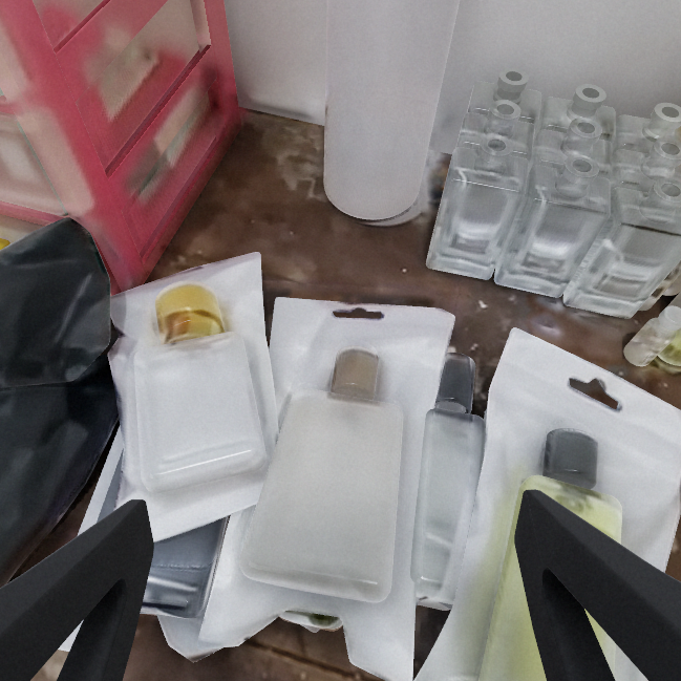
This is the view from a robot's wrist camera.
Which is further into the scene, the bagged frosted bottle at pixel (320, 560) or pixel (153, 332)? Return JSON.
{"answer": "pixel (153, 332)"}
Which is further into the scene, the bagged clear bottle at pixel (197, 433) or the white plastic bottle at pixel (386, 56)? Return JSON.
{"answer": "white plastic bottle"}
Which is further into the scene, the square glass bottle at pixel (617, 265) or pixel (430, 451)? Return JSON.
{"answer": "square glass bottle at pixel (617, 265)"}
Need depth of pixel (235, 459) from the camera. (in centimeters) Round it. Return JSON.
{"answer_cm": 19}
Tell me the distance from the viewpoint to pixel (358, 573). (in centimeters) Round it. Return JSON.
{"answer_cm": 18}
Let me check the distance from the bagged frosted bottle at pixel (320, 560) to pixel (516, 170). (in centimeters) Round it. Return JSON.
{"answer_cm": 19}
